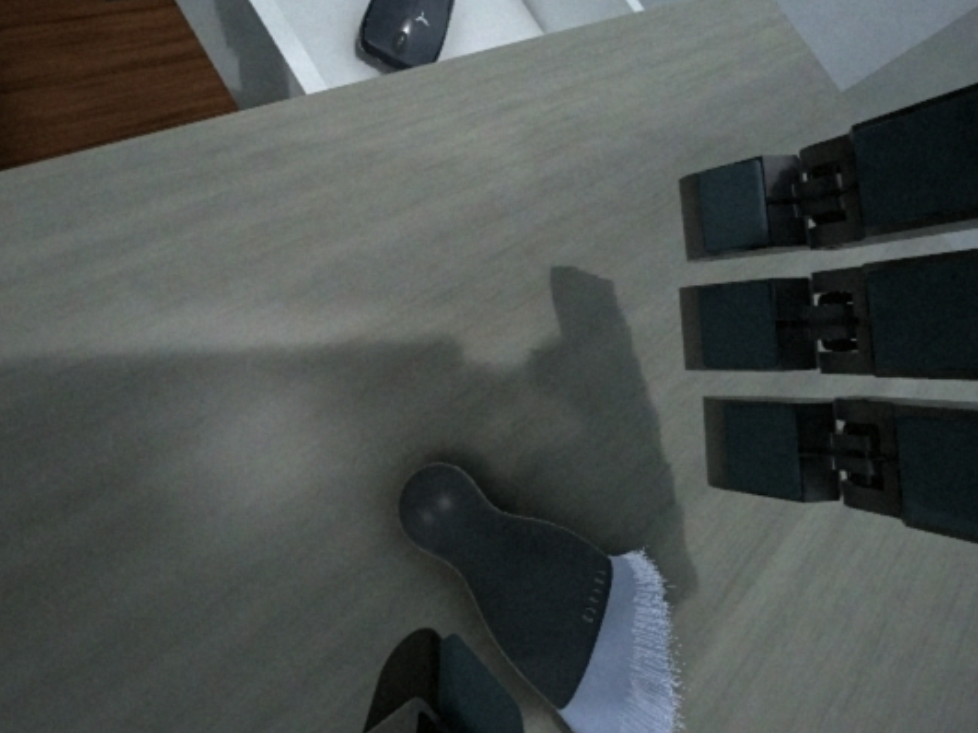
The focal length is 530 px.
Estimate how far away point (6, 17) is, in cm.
89.0
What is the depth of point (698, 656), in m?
0.179
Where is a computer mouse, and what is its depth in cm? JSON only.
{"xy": [415, 15], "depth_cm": 34.8}
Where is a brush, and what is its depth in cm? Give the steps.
Position in the image: (568, 603)
Edge pixels: (506, 657), (633, 550)
Size in pixels = sqrt((633 - 506)**2 + (657 - 550)**2) = 166 px
True size ~ 5.1 cm
Distance = focal length * true size / size in pixels = 530 * 5.1 / 166 = 16.3 cm
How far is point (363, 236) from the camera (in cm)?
18.2
